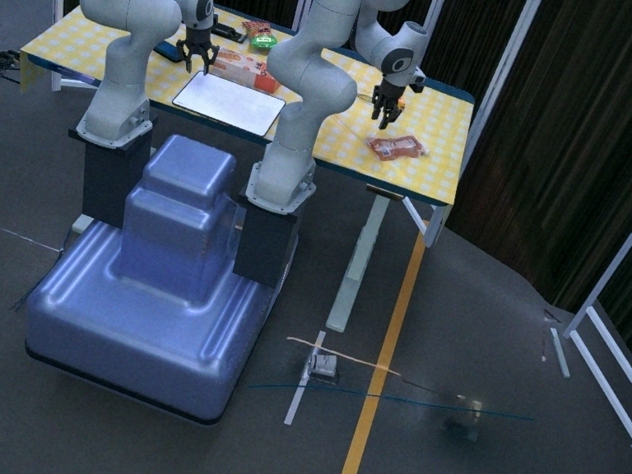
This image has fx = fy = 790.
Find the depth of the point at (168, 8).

I'd say 6.5 feet.

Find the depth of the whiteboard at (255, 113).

I'd say 8.0 feet.

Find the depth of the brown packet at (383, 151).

I'd say 8.0 feet.

